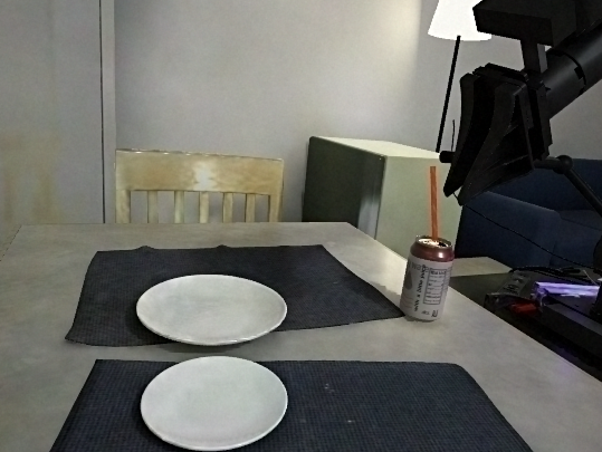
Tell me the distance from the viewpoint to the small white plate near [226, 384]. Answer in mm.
477
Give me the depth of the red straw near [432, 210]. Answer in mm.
673
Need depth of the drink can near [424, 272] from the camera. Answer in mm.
649
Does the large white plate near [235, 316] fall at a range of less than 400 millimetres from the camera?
Nope
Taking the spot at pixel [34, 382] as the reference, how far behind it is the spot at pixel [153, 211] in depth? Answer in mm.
676
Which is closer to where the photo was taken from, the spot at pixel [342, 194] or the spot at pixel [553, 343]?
spot at pixel [553, 343]
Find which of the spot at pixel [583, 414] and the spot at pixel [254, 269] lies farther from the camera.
spot at pixel [254, 269]
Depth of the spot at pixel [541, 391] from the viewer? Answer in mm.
534
